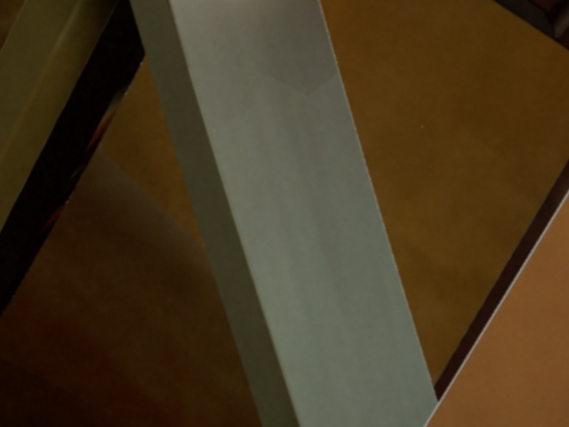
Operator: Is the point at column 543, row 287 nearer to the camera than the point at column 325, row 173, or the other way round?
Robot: The point at column 543, row 287
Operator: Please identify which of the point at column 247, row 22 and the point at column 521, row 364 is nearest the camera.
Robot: The point at column 521, row 364
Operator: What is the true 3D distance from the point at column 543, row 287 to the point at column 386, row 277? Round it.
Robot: 26 cm
